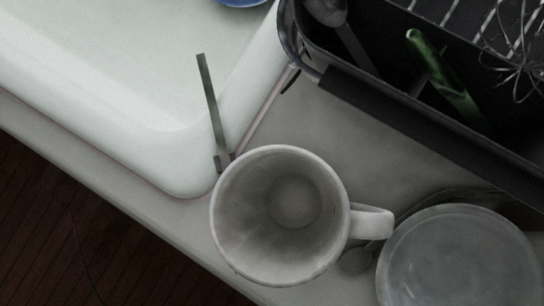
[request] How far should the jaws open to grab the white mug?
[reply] 93mm
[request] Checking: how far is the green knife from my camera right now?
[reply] 260mm
